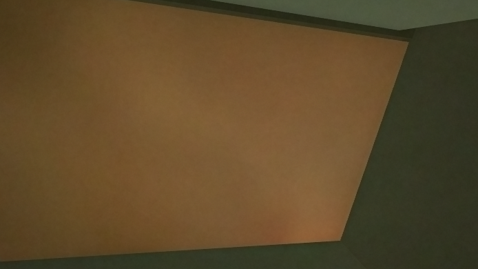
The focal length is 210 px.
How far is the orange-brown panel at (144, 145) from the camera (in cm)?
23.2
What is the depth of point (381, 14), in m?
0.177
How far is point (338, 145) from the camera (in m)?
0.259
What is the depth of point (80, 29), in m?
0.178
